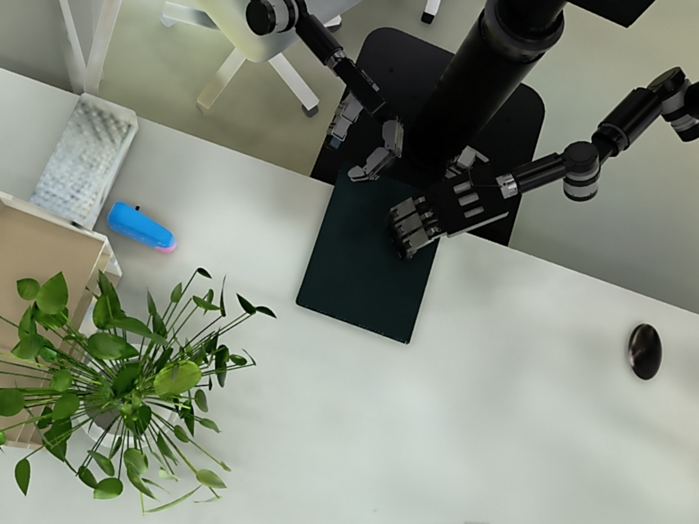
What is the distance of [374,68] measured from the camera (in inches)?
78.78

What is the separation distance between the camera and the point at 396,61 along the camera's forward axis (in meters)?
2.02

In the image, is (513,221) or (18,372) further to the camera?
(513,221)

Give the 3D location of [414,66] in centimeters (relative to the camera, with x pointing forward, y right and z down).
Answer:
(202.9, 18.3, -55.6)

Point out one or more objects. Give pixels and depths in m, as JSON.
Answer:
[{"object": "blue tissue pack", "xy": [133, 220], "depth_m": 1.324}, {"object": "black computer mouse", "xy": [646, 353], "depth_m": 1.498}, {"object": "potted plant", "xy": [137, 396], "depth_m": 1.005}, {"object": "white rectangular box", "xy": [92, 173], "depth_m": 1.341}]

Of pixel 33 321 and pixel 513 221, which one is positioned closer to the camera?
pixel 33 321

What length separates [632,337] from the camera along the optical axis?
152.4cm

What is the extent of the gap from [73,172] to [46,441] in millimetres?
524

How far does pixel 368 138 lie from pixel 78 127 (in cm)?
81.4

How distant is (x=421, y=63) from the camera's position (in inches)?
80.17

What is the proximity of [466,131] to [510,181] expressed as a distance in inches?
17.86

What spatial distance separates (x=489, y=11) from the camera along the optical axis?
1402mm

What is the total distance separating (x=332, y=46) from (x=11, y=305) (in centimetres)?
73.2

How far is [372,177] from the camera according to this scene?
4.452 feet

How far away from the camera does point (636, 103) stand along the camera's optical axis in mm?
1363

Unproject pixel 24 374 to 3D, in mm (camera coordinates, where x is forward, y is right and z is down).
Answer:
(1030, -470, 163)

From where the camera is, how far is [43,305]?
3.323ft

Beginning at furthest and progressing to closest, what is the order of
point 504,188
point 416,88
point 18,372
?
point 416,88 > point 504,188 > point 18,372
